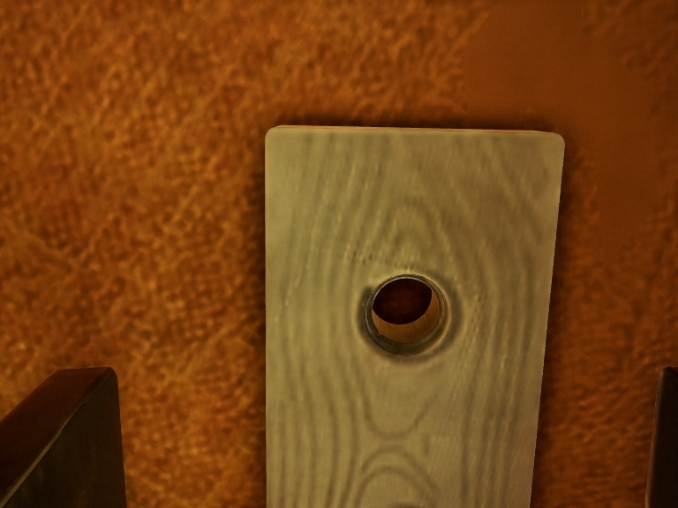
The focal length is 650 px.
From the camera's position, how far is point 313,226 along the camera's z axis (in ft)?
0.282

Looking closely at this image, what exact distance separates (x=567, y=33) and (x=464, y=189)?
0.029 metres

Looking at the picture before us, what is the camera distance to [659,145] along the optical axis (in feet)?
0.314

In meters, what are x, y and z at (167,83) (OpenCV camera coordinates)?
(-0.025, -0.024, 0.093)

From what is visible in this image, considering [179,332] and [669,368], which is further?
[179,332]

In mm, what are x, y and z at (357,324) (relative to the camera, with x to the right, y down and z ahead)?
(3, 10, 89)

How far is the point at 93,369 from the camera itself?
7.8 centimetres

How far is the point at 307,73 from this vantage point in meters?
0.093

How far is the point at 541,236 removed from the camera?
3.40 inches

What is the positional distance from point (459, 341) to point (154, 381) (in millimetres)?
49

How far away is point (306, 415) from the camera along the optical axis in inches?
3.62

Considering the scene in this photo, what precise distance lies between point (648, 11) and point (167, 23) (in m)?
0.068

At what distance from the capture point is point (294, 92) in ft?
0.305

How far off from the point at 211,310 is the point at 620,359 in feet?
0.214

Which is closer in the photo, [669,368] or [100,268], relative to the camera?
[669,368]

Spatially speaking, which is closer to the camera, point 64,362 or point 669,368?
point 669,368

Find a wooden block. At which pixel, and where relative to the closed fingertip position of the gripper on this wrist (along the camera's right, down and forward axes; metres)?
[482, 220], offset (0.014, -0.027, -0.003)

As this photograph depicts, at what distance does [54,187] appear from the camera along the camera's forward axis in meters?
0.096
